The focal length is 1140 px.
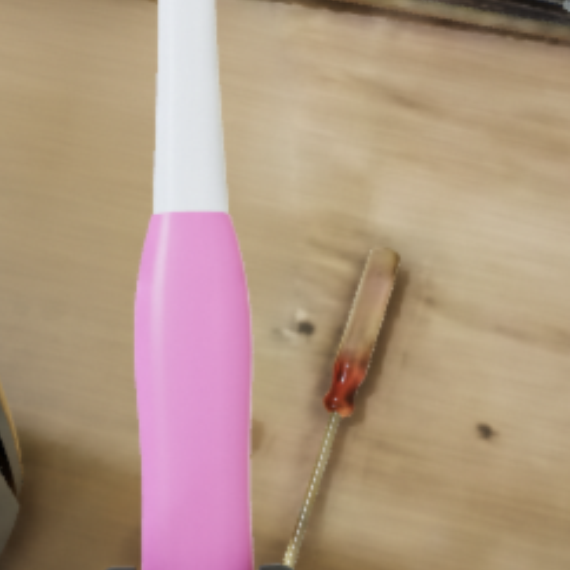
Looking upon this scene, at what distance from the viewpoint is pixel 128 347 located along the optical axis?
39.5 centimetres

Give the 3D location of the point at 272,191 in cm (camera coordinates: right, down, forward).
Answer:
(-0.5, -3.4, 42.2)

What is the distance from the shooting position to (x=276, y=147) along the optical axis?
0.429 m

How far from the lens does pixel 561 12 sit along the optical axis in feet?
1.514

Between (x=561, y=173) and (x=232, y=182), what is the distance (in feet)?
0.404

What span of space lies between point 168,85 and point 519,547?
29.7cm

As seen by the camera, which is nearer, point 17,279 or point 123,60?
point 17,279

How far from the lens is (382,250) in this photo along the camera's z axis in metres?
0.403

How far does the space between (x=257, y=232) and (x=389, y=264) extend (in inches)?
1.95

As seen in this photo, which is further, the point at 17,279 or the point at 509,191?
the point at 509,191

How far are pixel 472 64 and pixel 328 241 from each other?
0.316 ft

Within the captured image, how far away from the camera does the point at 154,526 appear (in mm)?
109

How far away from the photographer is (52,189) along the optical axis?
1.361 feet

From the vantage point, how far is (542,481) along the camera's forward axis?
0.390 meters

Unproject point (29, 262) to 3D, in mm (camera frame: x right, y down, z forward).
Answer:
(-92, -8, 403)

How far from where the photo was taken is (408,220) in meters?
0.422

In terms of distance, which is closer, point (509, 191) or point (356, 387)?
point (356, 387)
